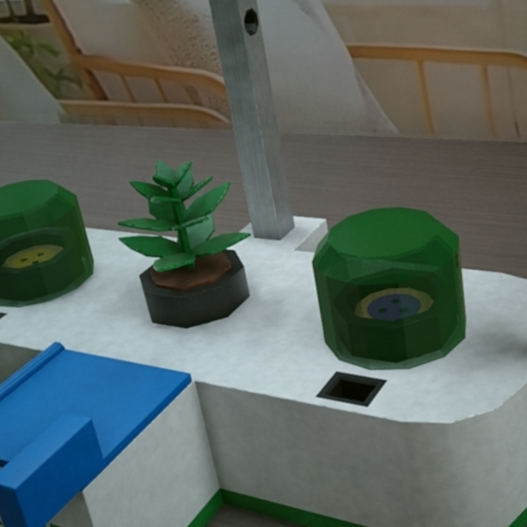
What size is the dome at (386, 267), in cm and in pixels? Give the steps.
Physical size ≈ 6.6 cm
Endpoints: (381, 208), (396, 369)
Apparent size = √((396 − 381)² + (369 − 208)²) = 162 px
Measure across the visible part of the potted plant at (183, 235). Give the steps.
Physical size ≈ 7.4 cm
Endpoints: (156, 163), (216, 320)
Apparent size = √((216 − 156)² + (320 − 163)²) = 168 px
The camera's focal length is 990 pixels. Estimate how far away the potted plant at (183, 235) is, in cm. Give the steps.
Distance = focal length × physical size / apparent size = 990 × 7.4 / 168 = 43.6 cm
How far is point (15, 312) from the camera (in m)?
0.47
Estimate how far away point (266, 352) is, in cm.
40.5
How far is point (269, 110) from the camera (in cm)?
47.9
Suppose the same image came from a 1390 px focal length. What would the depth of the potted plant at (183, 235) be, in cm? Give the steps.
Distance = focal length × physical size / apparent size = 1390 × 7.4 / 168 = 61.2 cm
